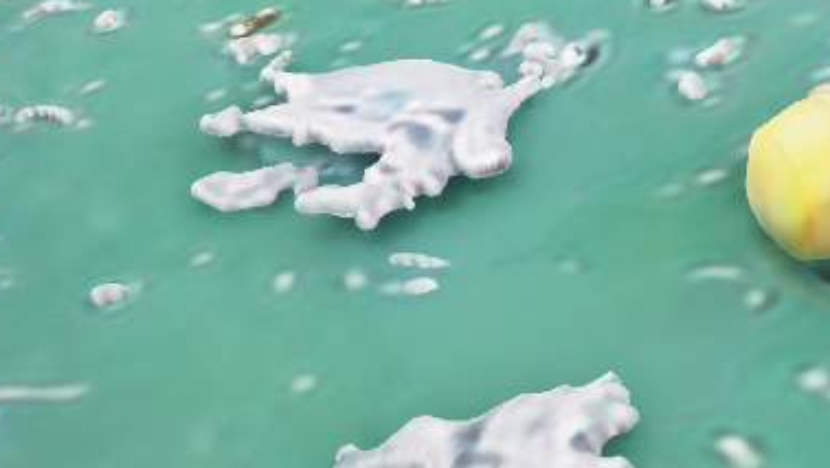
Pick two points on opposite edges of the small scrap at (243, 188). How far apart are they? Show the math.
Actual size: about 2.4 cm
Edges: (193, 196), (318, 178)
Size in the image = sqrt((318 - 193)^2 + (196 - 178)^2) = 126 px
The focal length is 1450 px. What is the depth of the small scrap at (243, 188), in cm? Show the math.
Depth = focal length * actual size / size in the image = 1450 * 2.4 / 126 = 27.6 cm
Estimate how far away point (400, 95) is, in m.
0.28
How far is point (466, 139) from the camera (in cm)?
26.2
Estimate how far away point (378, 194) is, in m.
0.25
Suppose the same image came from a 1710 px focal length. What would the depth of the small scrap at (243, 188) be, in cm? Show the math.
Depth = focal length * actual size / size in the image = 1710 * 2.4 / 126 = 32.6 cm
